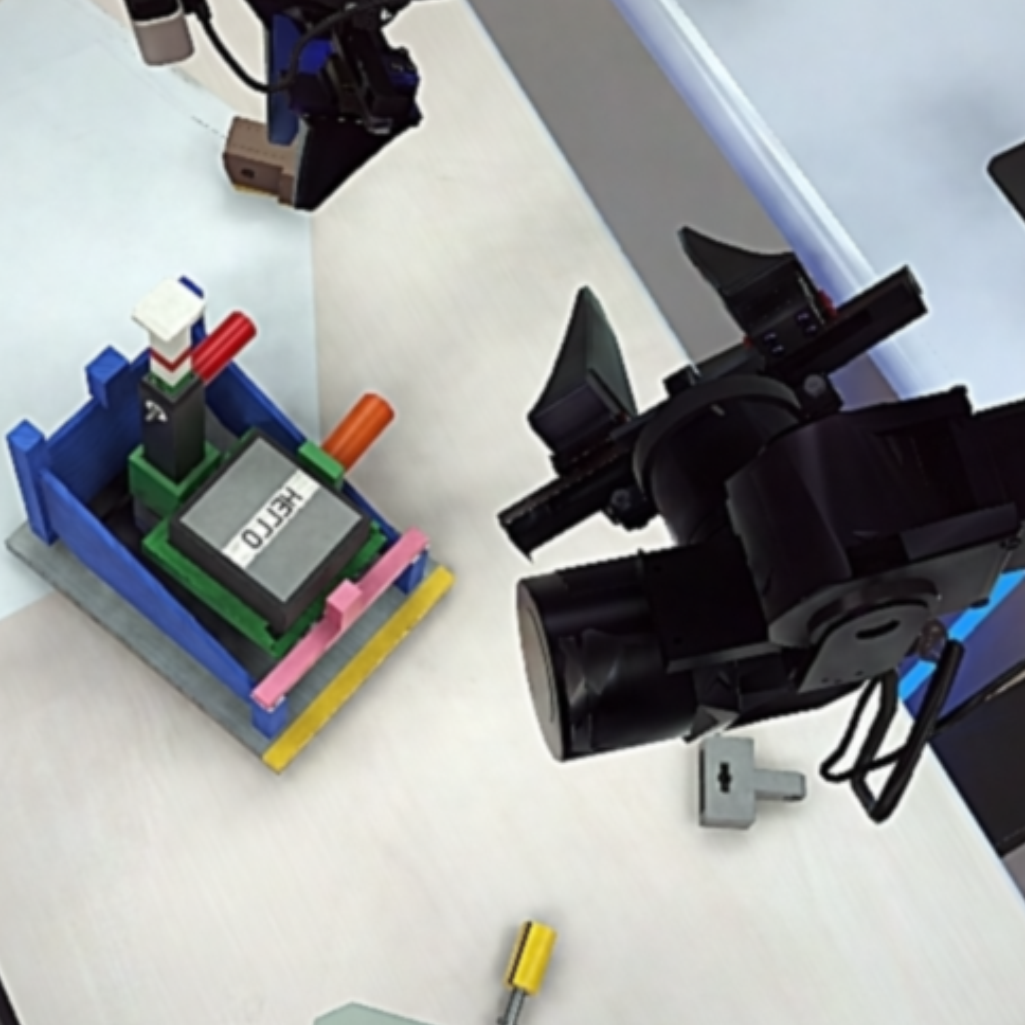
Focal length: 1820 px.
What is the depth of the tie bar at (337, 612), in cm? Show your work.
Actual size ≈ 11.2 cm
Endpoints: (255, 698), (417, 529)
Apparent size = sqrt((417 - 255)^2 + (698 - 529)^2) = 234 px
Depth = focal length * actual size / apparent size = 1820 * 11.2 / 234 = 87.1 cm
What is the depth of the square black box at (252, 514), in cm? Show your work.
Actual size ≈ 7.3 cm
Endpoints: (210, 476), (330, 584)
Apparent size = sqrt((330 - 210)^2 + (584 - 476)^2) = 161 px
Depth = focal length * actual size / apparent size = 1820 * 7.3 / 161 = 82.5 cm
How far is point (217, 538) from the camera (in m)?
0.81
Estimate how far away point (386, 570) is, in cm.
84.5
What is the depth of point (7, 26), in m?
1.00
